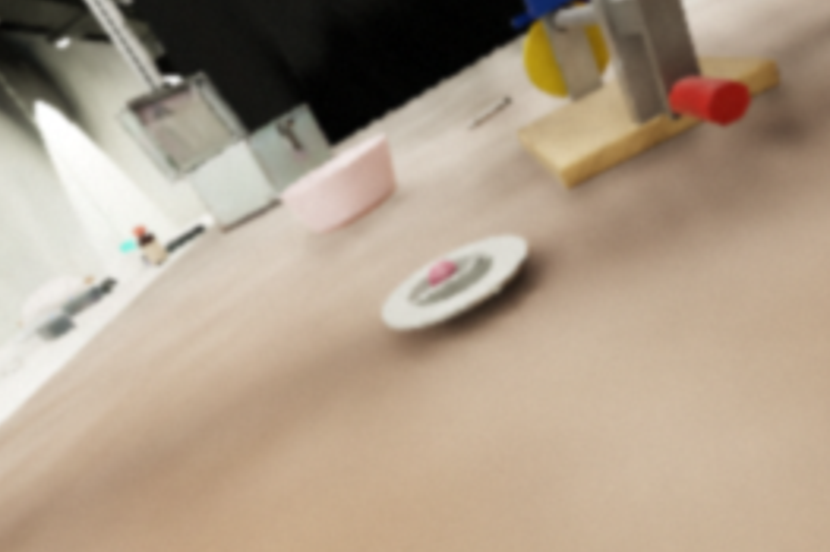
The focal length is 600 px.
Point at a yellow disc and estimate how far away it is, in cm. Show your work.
Pixel: (544, 74)
Edge pixels: (529, 35), (553, 97)
Size in pixels = sqrt((553 - 529)^2 + (97 - 35)^2) = 66 px
Physical size: about 4.6 cm
Distance from the camera = focal length * physical size / size in pixels = 600 * 4.6 / 66 = 41.8 cm
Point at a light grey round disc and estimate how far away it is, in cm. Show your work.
Pixel: (484, 266)
Edge pixels: (385, 318), (526, 247)
Size in pixels = sqrt((526 - 385)^2 + (318 - 247)^2) = 158 px
Physical size: about 7.1 cm
Distance from the camera = focal length * physical size / size in pixels = 600 * 7.1 / 158 = 27.0 cm
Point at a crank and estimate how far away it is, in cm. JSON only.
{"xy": [629, 7], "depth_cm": 26.2}
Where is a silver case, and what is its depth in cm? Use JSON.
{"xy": [184, 140], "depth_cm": 114.5}
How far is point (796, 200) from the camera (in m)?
0.206
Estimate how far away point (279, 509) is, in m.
0.209
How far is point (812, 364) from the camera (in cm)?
14.2
